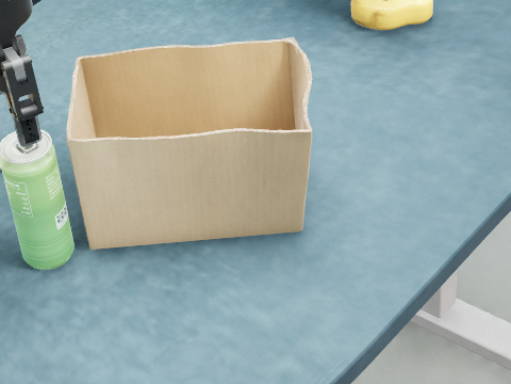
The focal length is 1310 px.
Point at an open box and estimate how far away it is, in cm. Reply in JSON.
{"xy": [162, 129], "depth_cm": 142.8}
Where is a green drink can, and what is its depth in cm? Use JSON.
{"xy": [35, 236], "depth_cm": 132.4}
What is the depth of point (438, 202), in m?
1.370
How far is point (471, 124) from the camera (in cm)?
146.1
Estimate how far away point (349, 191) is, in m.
1.398
